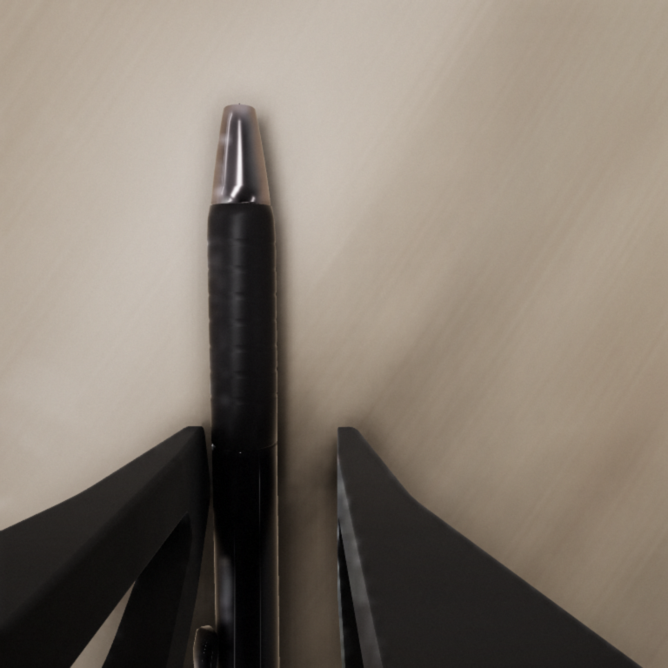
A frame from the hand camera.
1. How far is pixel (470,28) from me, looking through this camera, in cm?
10.7 centimetres
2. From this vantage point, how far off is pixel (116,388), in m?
0.113 metres
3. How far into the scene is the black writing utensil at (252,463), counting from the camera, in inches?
4.1 inches
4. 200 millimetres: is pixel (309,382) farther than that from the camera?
no
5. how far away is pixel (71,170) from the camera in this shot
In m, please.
0.109 metres
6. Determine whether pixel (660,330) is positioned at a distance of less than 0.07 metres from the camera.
no
